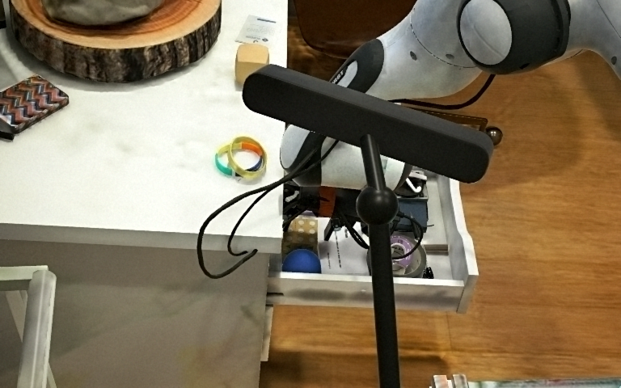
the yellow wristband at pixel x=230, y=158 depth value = 1.34 m
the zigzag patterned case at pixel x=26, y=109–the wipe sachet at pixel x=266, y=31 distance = 0.43 m
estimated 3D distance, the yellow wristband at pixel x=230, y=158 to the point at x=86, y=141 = 0.22 m
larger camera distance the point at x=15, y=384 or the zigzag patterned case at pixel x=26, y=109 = the point at x=15, y=384
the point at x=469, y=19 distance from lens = 0.92 m
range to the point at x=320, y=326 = 2.09 m
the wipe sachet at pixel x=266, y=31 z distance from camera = 1.59 m
